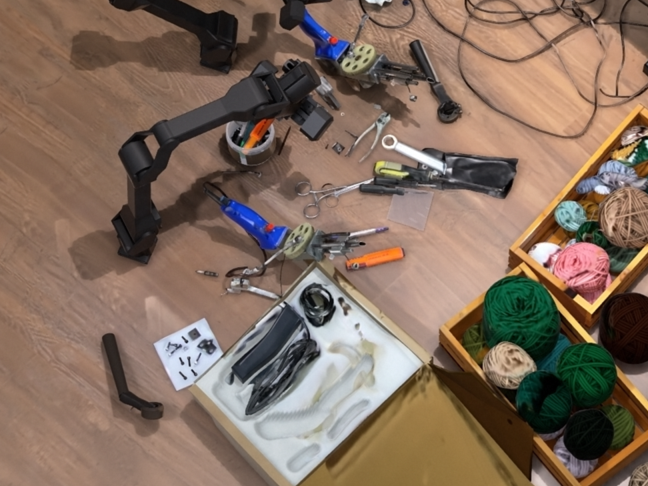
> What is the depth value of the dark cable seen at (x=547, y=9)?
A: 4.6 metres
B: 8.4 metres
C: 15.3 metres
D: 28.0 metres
A
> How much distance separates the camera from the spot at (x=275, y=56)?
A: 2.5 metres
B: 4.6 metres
B
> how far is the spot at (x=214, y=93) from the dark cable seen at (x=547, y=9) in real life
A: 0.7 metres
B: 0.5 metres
A
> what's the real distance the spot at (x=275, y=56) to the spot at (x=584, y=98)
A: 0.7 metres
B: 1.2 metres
A
